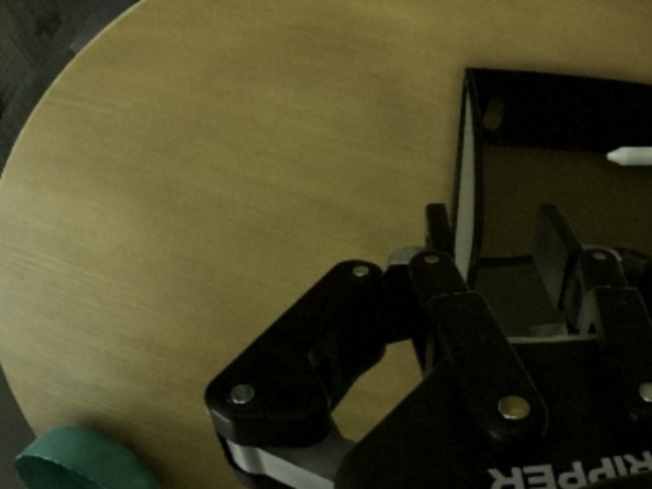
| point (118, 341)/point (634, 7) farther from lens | Point (118, 341) |
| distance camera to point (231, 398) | 0.084 m |
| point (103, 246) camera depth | 0.321 m |
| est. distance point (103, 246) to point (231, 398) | 0.278 m |
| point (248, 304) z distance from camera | 0.323 m |
